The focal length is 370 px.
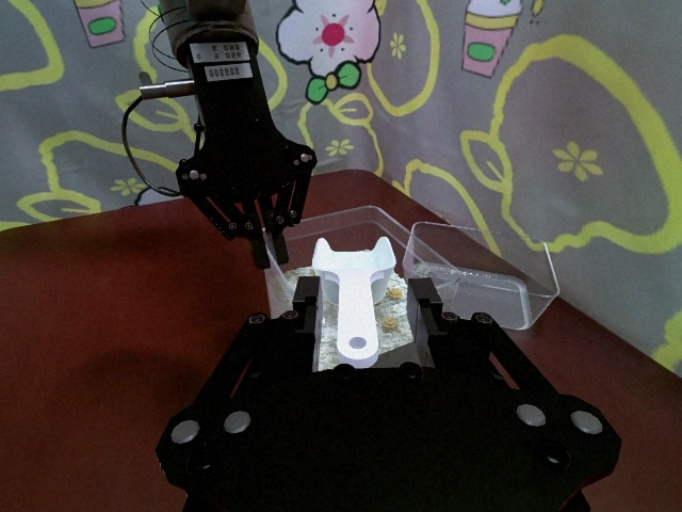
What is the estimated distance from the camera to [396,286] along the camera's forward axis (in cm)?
27.4

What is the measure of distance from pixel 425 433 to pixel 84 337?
37.9cm

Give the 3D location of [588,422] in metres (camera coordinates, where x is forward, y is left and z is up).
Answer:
(0.072, -0.049, -0.033)

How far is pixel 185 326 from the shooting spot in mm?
359

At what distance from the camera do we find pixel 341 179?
26.32 inches

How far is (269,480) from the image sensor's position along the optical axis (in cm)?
6.6

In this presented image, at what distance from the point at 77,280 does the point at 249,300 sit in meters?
0.206

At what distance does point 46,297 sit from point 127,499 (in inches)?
10.49

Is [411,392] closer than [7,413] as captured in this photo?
Yes

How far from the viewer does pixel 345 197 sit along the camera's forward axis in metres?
0.605

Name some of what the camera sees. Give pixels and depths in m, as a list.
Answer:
- white plastic scoop (351,270): 0.217 m

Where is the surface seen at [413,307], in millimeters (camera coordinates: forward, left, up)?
(128, -25, -18)

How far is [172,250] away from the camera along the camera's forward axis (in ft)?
1.550

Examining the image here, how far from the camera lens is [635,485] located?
24.1cm

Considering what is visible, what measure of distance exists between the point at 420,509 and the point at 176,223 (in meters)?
0.540

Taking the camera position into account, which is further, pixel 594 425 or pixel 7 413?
pixel 7 413

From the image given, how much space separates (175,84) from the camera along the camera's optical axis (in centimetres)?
22.7

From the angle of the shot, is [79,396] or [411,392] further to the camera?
[79,396]
